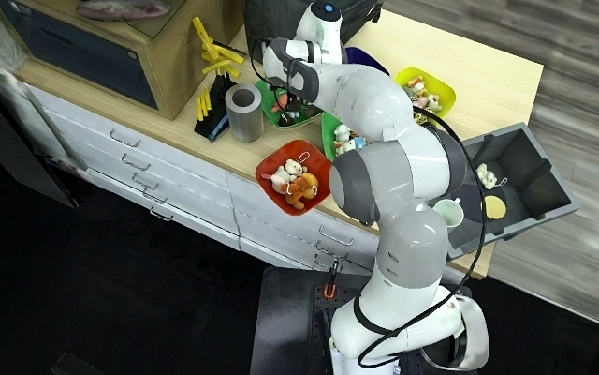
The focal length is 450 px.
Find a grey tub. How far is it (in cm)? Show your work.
Position in the image: (538, 199)
Endpoints: (500, 128), (531, 227)
Size in pixels = sqrt((531 - 500)^2 + (227 - 128)^2) = 104 px
Real size: about 28.2 cm
Depth = focal length * real size / size in pixels = 450 * 28.2 / 104 = 122.0 cm
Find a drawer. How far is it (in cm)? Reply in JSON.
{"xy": [216, 210], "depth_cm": 170.0}
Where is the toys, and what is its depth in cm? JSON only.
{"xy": [289, 166], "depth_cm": 127.7}
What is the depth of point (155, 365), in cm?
188.9
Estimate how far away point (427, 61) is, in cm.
152.5
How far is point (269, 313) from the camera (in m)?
1.244
